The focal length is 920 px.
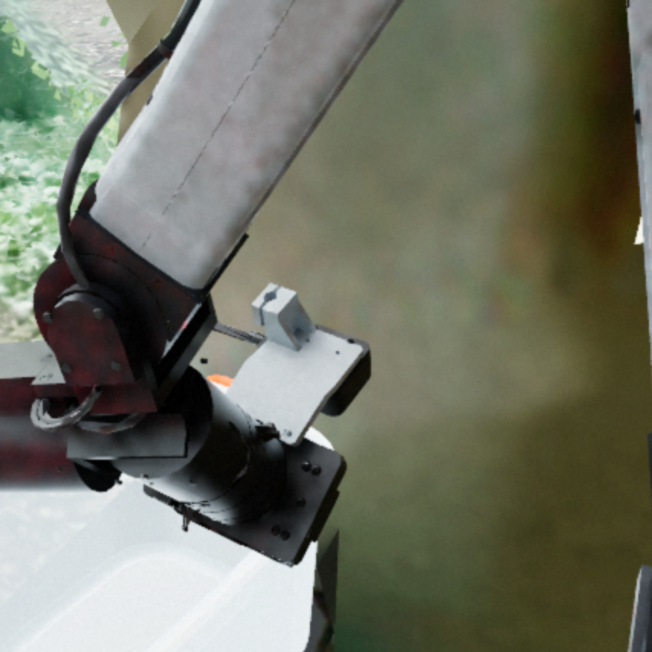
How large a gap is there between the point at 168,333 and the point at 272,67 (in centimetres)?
10.5

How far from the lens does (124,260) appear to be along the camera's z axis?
0.352 m

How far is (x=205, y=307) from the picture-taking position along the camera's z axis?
43.1 cm

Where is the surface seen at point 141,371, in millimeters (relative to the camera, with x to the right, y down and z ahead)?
(-74, 19, 363)

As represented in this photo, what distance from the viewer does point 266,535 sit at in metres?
0.478

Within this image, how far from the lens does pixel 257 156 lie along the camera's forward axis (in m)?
0.332

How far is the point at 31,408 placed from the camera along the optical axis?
0.416 meters

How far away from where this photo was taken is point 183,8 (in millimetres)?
339

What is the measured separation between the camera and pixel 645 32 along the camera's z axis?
283mm

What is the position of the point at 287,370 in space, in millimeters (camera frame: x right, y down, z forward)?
(-22, 26, 506)

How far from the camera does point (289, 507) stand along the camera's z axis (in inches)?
18.93

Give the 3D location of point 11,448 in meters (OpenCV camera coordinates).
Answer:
(-0.147, 0.057, 0.418)

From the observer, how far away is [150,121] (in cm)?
33.4
